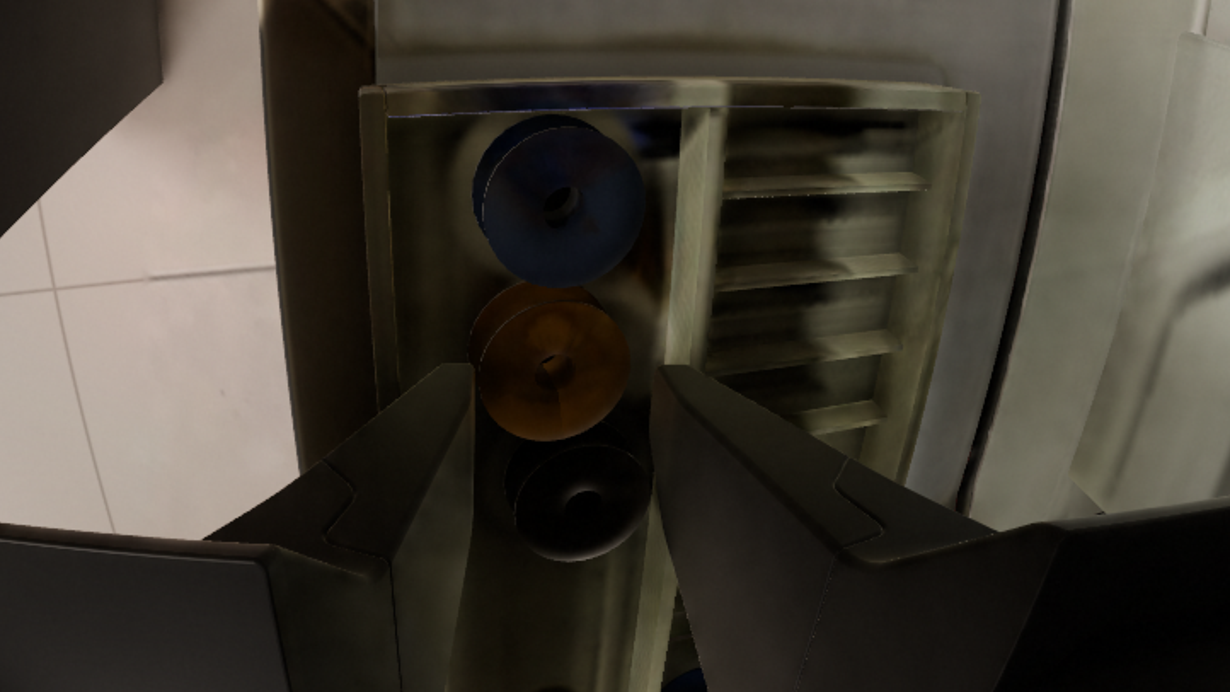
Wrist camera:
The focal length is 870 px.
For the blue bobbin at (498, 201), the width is 2.3 centimetres.
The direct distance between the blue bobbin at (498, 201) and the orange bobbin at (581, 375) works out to 2.8 centimetres.
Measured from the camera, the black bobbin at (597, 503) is 13.0 centimetres away.
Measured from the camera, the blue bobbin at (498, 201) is 10.5 centimetres away.
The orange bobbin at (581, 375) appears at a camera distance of 11.8 centimetres.
